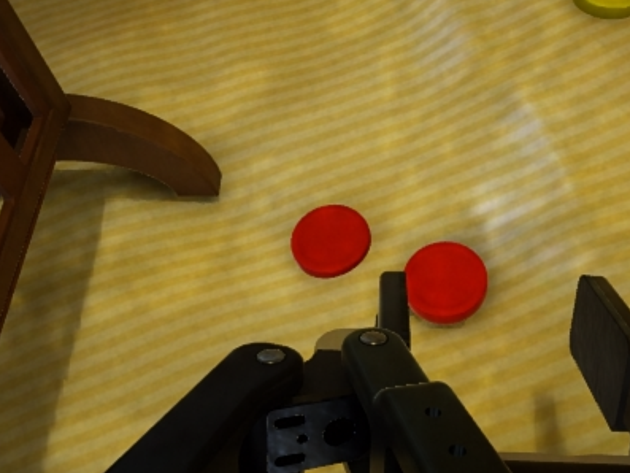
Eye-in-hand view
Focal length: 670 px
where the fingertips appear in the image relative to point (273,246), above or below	below
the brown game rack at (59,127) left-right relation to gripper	left
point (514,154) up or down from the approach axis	up
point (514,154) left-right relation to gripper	right
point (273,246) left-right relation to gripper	left
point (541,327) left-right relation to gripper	right
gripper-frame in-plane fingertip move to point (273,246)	left: 7.2 centimeters, down: 2.2 centimeters
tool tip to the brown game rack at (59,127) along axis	8.4 centimeters
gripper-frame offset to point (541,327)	right: 2.9 centimeters, down: 3.7 centimeters, forward: 5.6 centimeters
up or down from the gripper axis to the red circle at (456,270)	down
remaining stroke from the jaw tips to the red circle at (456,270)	7.4 centimeters
